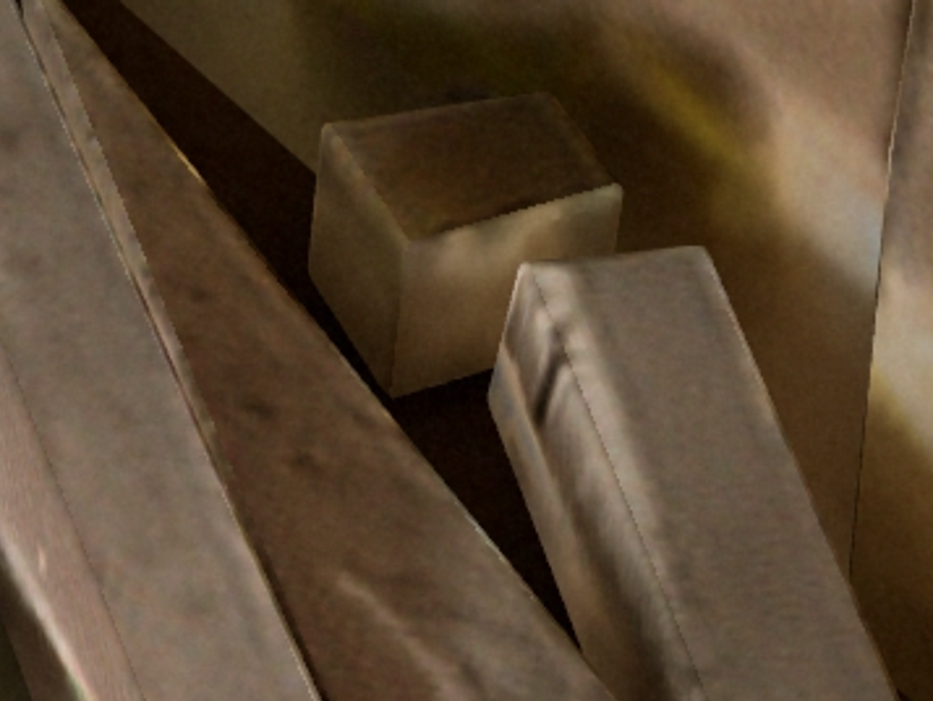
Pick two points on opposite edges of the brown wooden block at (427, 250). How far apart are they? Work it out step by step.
Physical size ≈ 3.7 cm
Edge pixels: (308, 267), (618, 223)
Apparent size = sqrt((618 - 308)^2 + (267 - 223)^2) = 313 px
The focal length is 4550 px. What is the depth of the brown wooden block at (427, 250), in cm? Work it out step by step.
Distance = focal length * physical size / apparent size = 4550 * 3.7 / 313 = 53.8 cm
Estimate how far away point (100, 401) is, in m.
0.445
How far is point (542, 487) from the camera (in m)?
0.480
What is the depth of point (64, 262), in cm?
45.8
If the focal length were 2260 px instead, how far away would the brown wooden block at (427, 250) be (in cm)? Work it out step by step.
Distance = focal length * physical size / apparent size = 2260 * 3.7 / 313 = 26.7 cm
